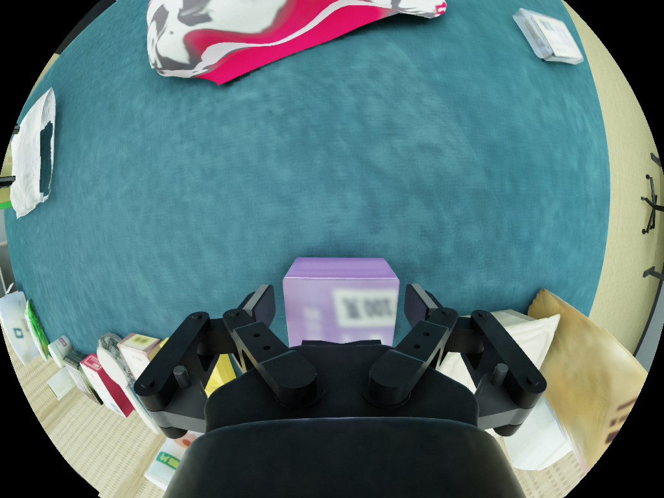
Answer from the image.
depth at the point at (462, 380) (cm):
13.4
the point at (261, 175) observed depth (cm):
15.9
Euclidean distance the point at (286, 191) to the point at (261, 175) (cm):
2.2
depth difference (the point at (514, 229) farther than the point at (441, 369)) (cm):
3.1
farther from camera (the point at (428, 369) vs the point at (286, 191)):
point at (286, 191)
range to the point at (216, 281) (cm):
18.0
